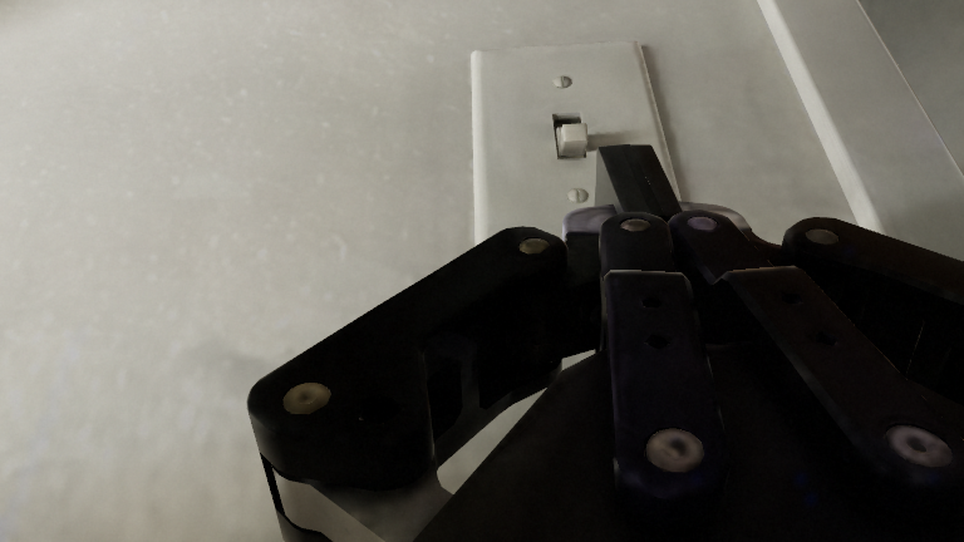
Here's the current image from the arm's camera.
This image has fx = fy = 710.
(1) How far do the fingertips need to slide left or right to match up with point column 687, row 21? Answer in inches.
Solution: right: 2.2 inches
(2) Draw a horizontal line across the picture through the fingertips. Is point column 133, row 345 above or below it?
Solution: below
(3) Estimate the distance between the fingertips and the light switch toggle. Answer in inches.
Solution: 3.1 inches
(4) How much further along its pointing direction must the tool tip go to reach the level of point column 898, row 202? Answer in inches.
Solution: 1.9 inches
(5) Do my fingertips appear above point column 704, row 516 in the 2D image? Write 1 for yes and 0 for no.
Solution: 1
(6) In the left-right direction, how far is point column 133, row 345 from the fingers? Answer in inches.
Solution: left: 5.5 inches
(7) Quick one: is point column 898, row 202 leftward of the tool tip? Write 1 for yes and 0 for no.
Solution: 0
